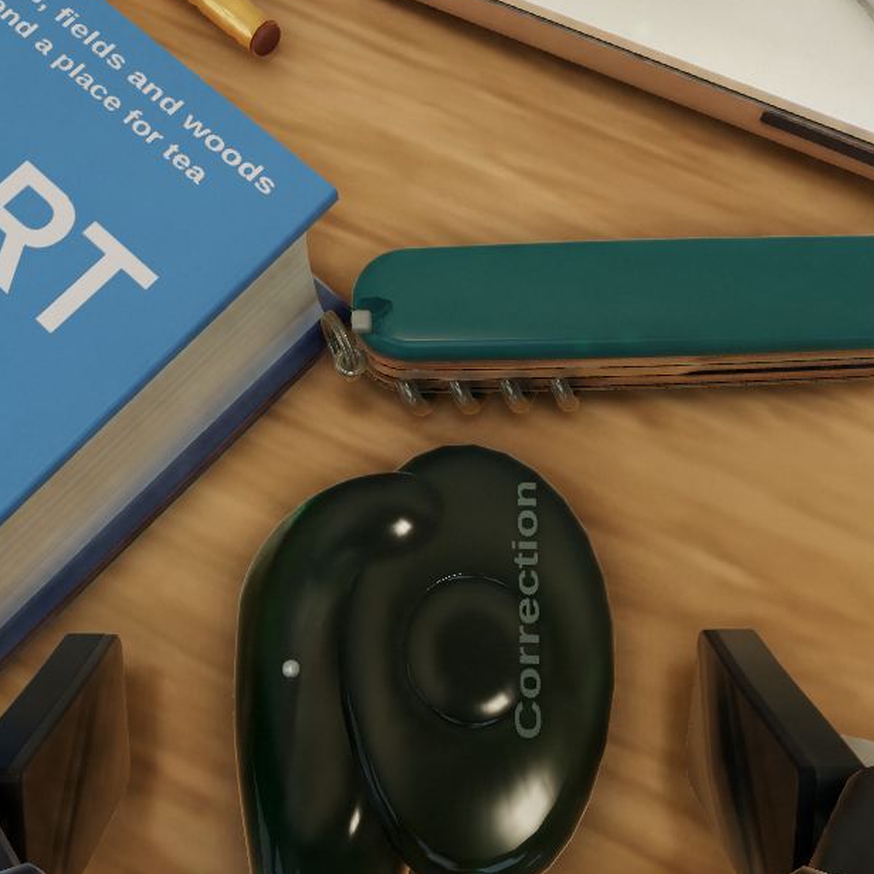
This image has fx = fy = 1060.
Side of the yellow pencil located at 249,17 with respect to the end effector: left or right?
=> left
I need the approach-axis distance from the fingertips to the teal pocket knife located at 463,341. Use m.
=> 0.015 m
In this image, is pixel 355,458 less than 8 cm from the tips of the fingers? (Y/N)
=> Y
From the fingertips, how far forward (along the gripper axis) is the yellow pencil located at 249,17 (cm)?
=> 5.8 cm
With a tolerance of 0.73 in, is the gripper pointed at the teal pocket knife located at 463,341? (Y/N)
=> N
